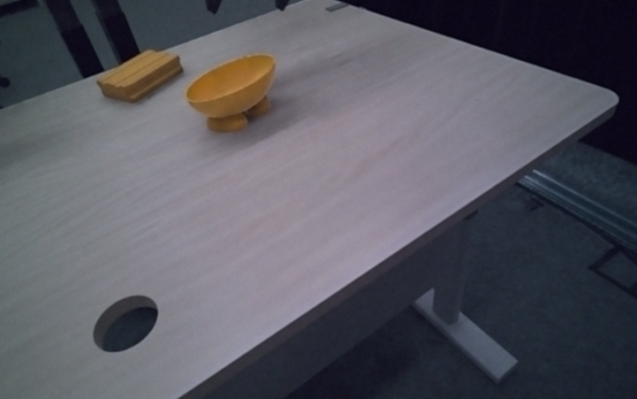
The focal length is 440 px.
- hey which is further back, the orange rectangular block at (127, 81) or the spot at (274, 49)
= spot at (274, 49)
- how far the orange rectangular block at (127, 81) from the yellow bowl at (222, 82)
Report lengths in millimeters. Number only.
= 158
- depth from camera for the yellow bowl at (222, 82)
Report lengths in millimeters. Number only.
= 549
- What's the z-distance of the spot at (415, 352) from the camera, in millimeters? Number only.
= 946
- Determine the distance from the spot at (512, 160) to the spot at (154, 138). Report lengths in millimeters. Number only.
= 412
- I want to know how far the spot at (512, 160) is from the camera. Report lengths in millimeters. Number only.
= 426
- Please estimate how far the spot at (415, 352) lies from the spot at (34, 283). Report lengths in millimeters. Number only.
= 772
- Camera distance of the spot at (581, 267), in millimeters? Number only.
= 1055
